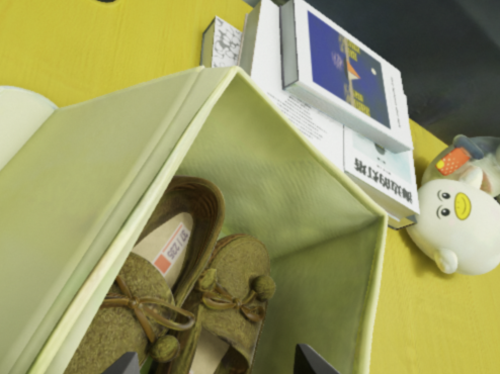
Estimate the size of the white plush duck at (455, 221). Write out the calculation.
True size ≈ 18.3 cm
Edge pixels: (433, 180), (483, 273)
Size in pixels = √((483 − 433)² + (273 − 180)²) = 106 px
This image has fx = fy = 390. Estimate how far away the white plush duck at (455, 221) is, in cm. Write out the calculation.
Distance = focal length × true size ÷ size in pixels = 390 × 18.3 ÷ 106 = 67.3 cm
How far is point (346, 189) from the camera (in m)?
0.332
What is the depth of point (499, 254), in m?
0.656
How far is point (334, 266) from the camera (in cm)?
35.8
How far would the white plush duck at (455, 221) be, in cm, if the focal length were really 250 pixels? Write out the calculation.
Distance = focal length × true size ÷ size in pixels = 250 × 18.3 ÷ 106 = 43.2 cm
